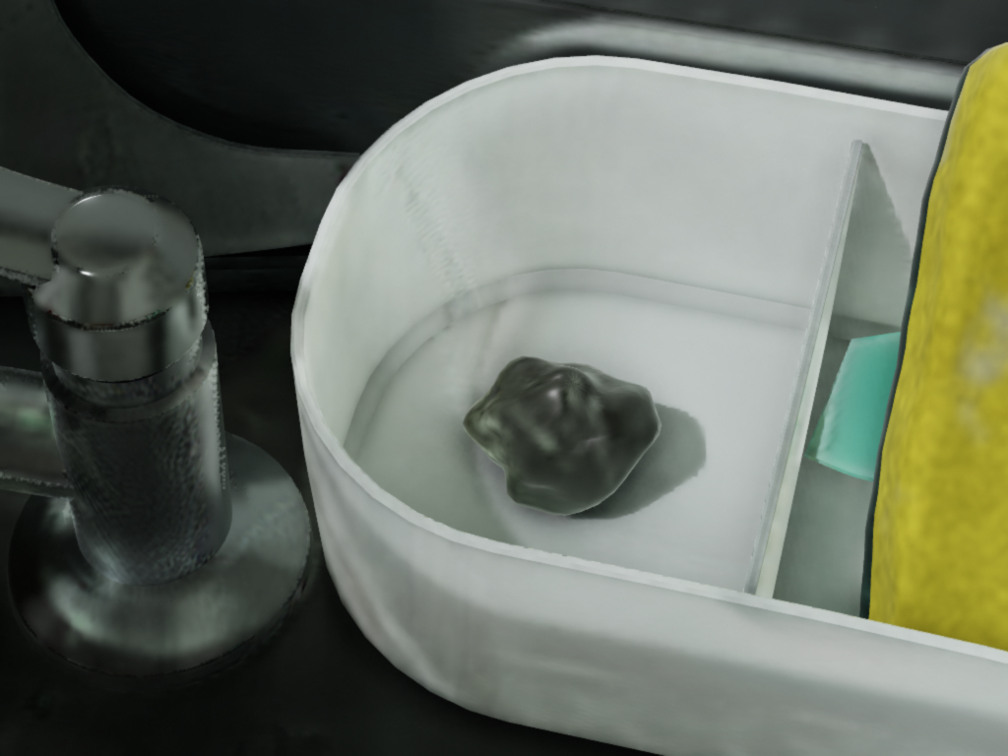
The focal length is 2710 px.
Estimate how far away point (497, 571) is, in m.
0.423
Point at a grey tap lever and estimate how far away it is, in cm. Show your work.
Pixel: (98, 324)
Endpoints: (104, 186), (104, 380)
Size in the image = 380 − 186 = 194 px
Real size ≈ 3.0 cm
Distance = focal length × real size / size in the image = 2710 × 3.0 / 194 = 41.9 cm
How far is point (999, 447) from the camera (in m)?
0.431
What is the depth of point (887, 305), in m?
0.505
